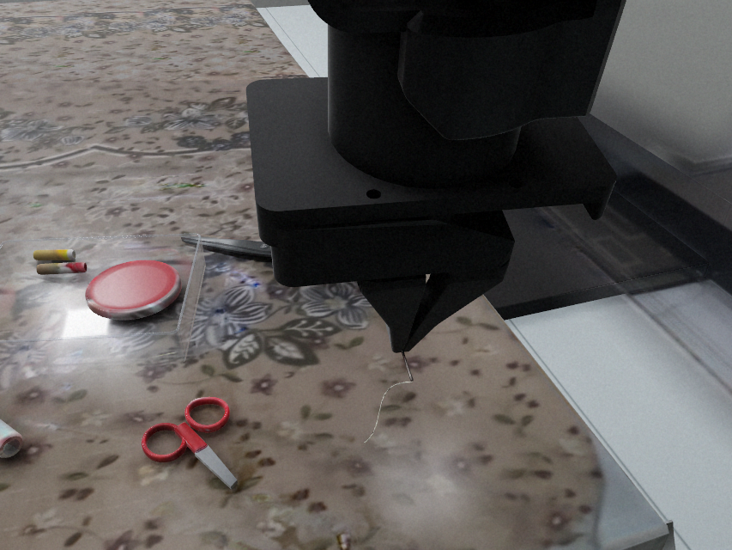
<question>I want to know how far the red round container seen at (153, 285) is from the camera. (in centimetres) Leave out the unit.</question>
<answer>35.1</answer>
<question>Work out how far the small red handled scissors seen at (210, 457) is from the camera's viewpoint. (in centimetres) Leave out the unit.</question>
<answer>26.4</answer>
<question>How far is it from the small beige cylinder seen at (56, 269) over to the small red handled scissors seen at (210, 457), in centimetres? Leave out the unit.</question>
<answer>16.5</answer>
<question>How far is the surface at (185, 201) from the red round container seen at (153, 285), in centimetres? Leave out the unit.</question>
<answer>10.5</answer>
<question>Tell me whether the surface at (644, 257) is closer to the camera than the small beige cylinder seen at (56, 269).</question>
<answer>no</answer>
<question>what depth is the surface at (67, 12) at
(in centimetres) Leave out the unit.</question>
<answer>82.7</answer>
